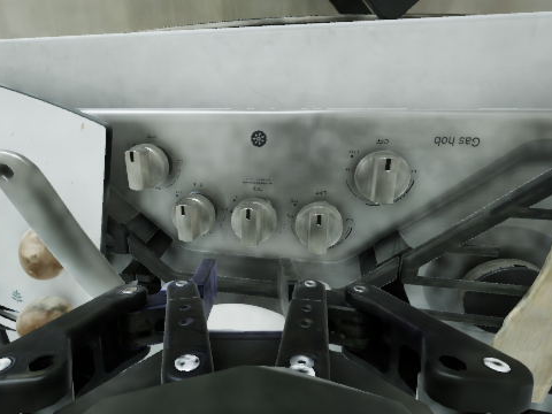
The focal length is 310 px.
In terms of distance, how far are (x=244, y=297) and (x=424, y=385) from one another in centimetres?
33.7

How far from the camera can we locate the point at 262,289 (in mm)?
316

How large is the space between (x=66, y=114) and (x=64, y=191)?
76 millimetres

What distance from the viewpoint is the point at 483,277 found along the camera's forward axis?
1.044ft

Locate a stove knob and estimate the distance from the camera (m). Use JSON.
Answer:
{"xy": [250, 220], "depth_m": 0.281}

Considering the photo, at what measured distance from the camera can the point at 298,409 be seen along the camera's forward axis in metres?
0.033

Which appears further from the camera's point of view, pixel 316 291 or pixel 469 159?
pixel 469 159

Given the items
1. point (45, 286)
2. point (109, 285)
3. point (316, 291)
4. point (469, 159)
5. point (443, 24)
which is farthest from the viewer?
point (45, 286)

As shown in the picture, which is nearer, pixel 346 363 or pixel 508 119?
pixel 346 363

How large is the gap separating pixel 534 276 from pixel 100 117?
442 mm

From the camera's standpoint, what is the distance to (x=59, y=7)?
114.2 centimetres

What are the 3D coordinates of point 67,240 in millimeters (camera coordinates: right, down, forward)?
(-119, 19, 169)

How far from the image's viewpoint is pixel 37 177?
15.4 cm

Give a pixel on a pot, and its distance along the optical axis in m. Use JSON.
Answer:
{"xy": [90, 261], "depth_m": 0.177}

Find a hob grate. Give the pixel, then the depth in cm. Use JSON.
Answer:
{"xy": [516, 208], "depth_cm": 25.8}

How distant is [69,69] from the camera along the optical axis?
299 mm

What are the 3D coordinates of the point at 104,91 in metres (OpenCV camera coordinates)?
(-0.175, -0.117, 0.304)

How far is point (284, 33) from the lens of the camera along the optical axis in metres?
0.269

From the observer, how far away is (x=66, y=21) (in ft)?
3.799
